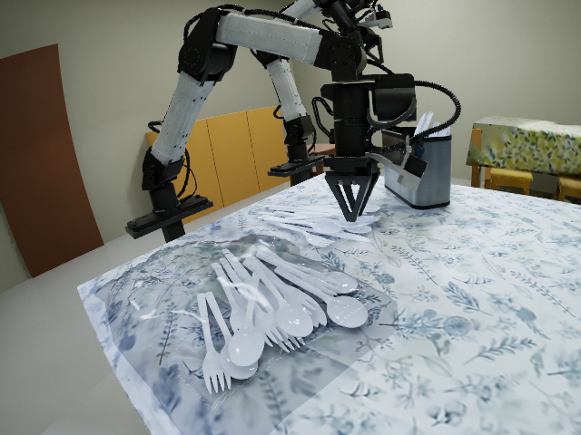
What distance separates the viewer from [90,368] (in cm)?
107.4

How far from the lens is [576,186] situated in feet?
3.920

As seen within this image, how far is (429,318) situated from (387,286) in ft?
0.229

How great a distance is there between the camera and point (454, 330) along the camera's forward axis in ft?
0.773

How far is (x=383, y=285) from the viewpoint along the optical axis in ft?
1.056

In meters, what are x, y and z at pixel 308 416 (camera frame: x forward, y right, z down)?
(0.185, 0.013, 0.148)

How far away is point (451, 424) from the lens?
151 mm

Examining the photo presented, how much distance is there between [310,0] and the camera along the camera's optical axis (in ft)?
2.186

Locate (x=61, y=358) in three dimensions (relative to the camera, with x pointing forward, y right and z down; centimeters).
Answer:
(111.8, -122.6, 75.5)

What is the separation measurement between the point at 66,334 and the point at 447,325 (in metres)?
1.907

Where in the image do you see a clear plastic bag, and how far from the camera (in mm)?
(171, 305), 290 mm

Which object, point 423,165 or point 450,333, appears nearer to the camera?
point 450,333

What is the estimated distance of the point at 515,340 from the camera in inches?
7.89

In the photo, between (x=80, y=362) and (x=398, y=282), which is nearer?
(x=398, y=282)

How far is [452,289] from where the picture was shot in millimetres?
290

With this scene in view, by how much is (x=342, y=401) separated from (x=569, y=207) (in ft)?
1.881

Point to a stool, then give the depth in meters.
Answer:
(521, 178), 1.446 meters

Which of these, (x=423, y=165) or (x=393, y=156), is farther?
(x=393, y=156)

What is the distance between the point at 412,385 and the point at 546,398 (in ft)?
0.384
